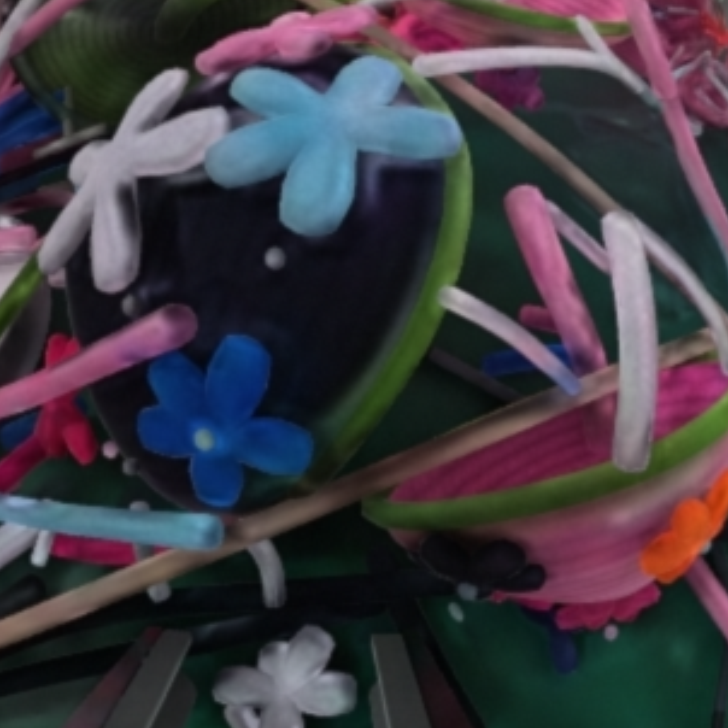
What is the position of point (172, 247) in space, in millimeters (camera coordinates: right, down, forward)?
(-37, -24, 109)

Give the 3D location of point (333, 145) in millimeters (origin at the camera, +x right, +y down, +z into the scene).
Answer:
(-5, -39, 96)

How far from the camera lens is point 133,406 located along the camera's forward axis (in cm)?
12.2

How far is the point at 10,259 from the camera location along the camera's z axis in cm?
18.2

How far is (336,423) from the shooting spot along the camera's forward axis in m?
0.109

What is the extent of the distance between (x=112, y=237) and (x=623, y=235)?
0.089 metres

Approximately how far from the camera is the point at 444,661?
0.136 metres

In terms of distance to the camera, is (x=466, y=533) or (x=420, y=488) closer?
(x=466, y=533)

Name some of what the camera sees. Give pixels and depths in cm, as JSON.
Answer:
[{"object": "small white flower", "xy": [273, 683], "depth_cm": 13.0}, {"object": "pink pipe cleaner strand", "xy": [109, 353], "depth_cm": 10.2}, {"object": "pink bowl", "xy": [468, 521], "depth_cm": 9.8}, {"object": "long wooden skewer", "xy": [555, 398], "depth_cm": 12.8}]

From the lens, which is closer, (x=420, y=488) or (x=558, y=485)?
(x=558, y=485)

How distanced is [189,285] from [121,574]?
0.063m

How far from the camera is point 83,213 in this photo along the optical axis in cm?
10.8

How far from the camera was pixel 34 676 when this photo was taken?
127 mm

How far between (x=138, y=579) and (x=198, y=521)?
0.070 ft

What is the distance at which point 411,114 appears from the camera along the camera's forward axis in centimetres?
10.1

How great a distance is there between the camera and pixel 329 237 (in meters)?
0.101

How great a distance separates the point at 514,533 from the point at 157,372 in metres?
0.073
